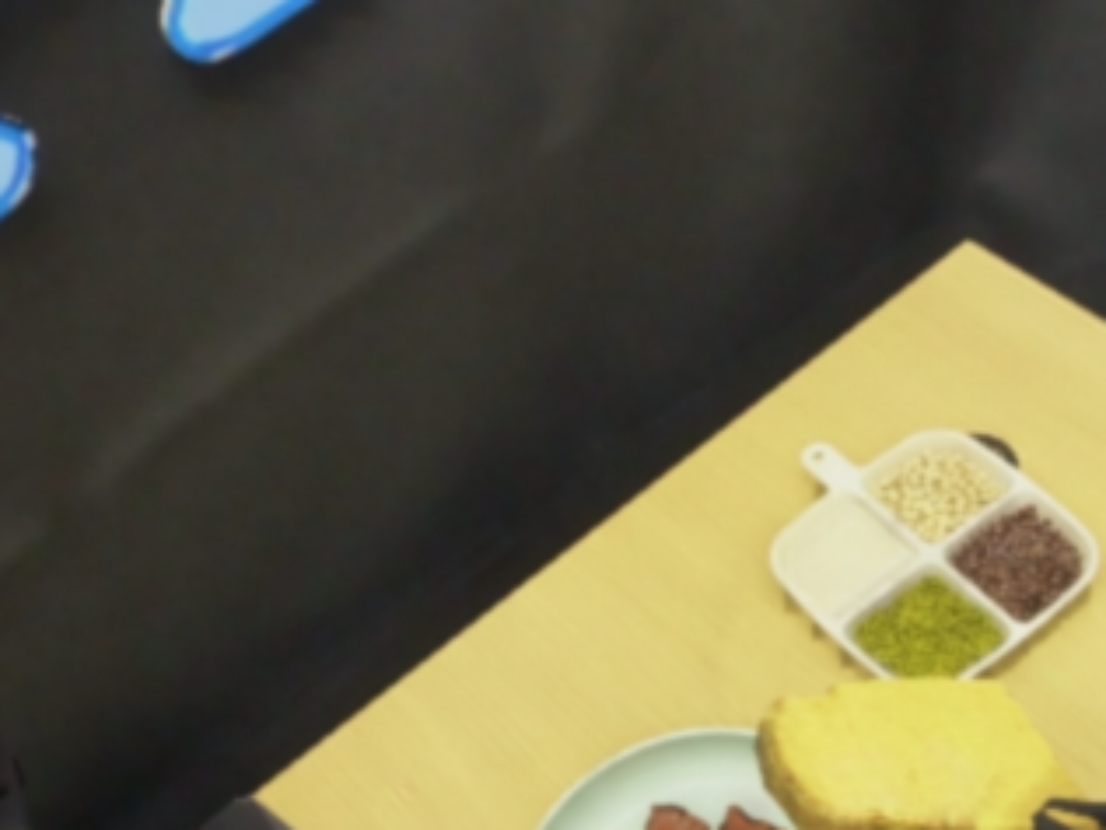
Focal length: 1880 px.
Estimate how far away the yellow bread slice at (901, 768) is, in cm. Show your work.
True size ~ 12.8 cm
Edge pixels: (759, 768), (1064, 768)
Size in the image = 1064 - 759 = 305 px
Depth = focal length * true size / size in the image = 1880 * 12.8 / 305 = 78.9 cm
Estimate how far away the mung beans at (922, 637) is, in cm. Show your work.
True size ~ 6.2 cm
Edge pixels: (889, 664), (967, 602)
Size in the image = sqrt((967 - 889)**2 + (664 - 602)**2) = 100 px
Depth = focal length * true size / size in the image = 1880 * 6.2 / 100 = 116.6 cm
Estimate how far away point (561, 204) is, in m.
1.190
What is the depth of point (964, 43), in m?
1.313
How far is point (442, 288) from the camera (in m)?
1.158
